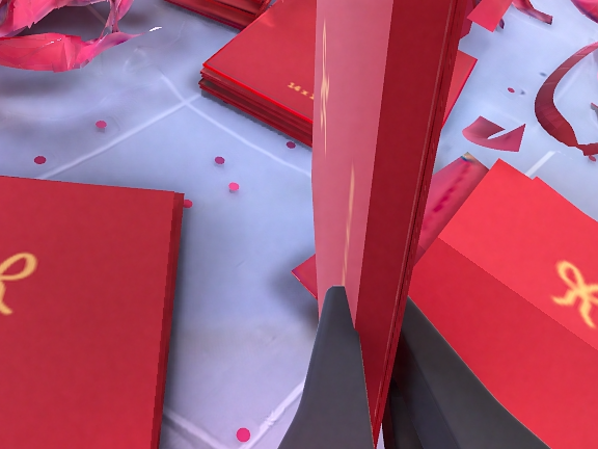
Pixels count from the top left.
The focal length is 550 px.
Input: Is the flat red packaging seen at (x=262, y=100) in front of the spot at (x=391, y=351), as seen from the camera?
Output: nope
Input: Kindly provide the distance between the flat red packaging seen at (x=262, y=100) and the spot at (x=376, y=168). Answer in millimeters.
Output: 267
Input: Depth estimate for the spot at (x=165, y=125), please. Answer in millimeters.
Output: 310
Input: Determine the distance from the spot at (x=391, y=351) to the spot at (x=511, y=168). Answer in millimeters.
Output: 263
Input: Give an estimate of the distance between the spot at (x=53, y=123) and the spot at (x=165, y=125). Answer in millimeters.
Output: 59
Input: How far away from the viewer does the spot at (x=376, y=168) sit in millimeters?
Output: 61
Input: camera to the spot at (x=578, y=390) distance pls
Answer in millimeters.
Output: 231
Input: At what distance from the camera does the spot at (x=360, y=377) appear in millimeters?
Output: 68
